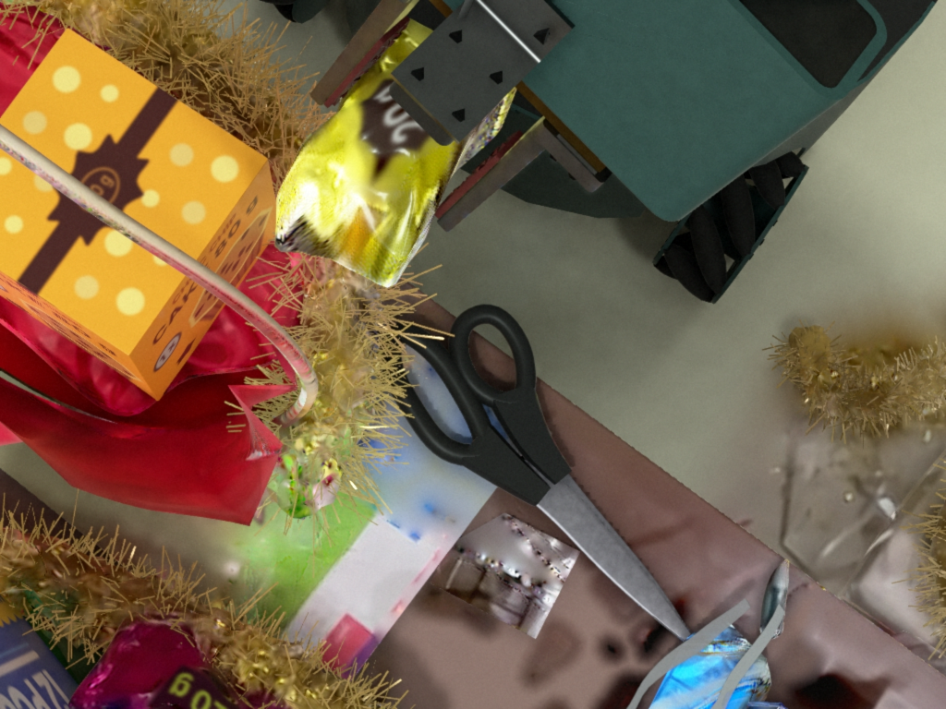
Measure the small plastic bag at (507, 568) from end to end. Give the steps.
Physical span ≈ 4.9 cm
Opposite edges: (456, 542), (557, 595)
Apparent span = √((557 − 456)² + (595 − 542)²) = 114 px
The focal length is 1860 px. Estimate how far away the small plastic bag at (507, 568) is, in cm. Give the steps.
Depth = focal length × physical span ÷ apparent span = 1860 × 4.9 ÷ 114 = 79.9 cm
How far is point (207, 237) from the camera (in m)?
0.634
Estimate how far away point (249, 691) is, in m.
0.717
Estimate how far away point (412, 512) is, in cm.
79.2
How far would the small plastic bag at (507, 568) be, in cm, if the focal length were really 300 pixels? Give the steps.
Depth = focal length × physical span ÷ apparent span = 300 × 4.9 ÷ 114 = 12.9 cm
